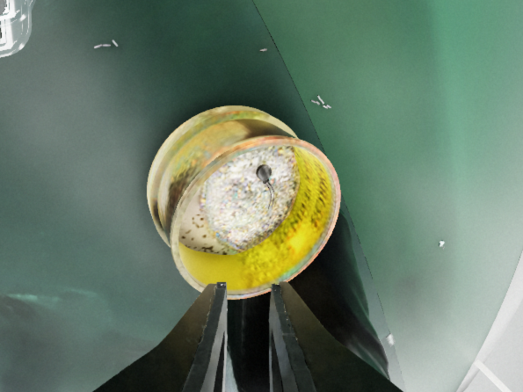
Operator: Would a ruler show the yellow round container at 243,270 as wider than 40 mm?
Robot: yes
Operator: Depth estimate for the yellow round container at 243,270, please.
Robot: 17.1 cm
